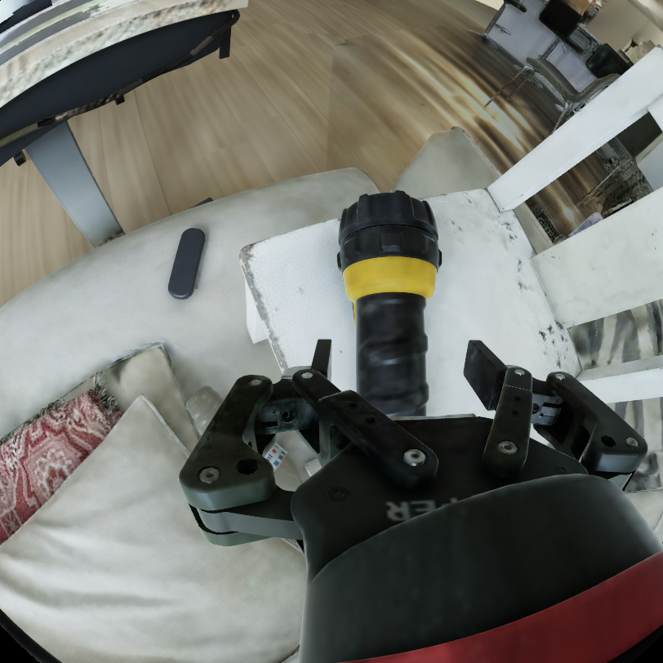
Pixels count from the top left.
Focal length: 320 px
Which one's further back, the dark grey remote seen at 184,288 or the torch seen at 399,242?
the dark grey remote
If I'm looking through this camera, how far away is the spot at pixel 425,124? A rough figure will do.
133 centimeters
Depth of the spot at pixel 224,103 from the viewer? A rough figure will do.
107 centimeters
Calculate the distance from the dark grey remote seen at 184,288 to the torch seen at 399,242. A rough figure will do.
34 centimeters
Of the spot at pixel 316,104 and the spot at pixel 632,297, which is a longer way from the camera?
the spot at pixel 316,104
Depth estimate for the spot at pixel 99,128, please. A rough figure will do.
90 centimeters
